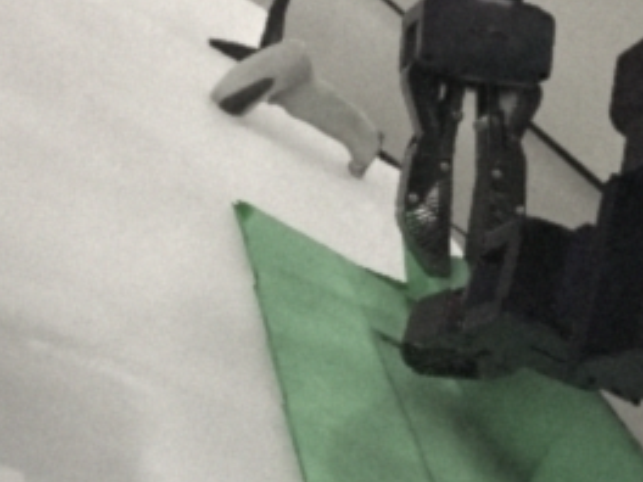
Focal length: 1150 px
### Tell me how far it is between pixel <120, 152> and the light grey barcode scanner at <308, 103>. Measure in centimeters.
33.8 cm

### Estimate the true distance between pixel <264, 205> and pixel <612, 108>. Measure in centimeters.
39.2 cm

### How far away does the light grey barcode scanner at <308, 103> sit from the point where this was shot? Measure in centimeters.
111.6 cm

